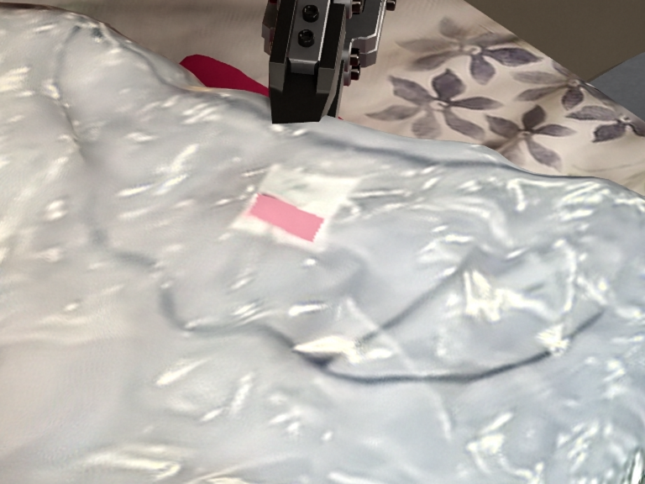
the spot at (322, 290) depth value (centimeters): 68.5
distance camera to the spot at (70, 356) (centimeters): 67.5
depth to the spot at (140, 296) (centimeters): 68.5
